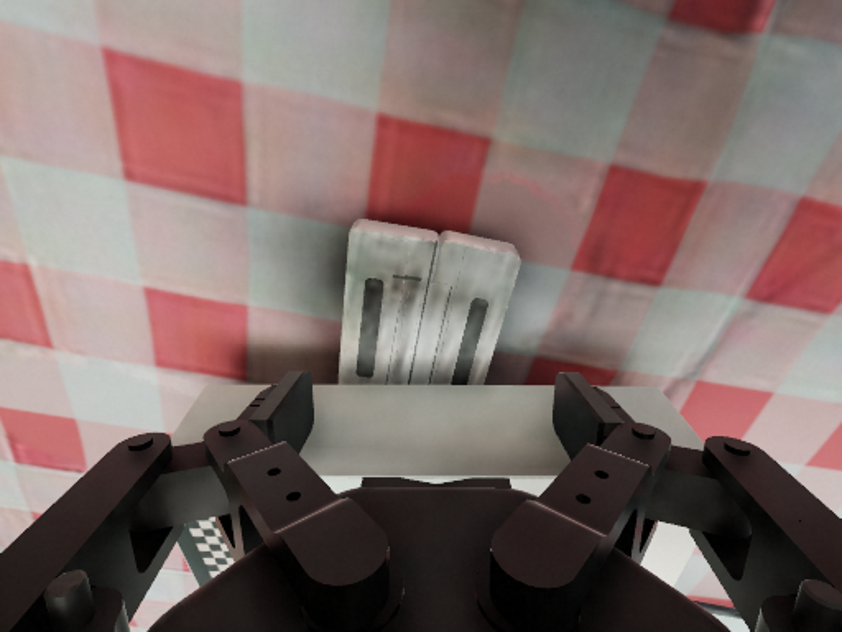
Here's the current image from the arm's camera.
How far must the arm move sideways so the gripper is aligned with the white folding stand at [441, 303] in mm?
Right: 3 mm.
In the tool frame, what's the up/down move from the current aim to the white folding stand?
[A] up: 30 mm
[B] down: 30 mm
A
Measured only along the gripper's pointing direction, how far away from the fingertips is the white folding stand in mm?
11 mm.
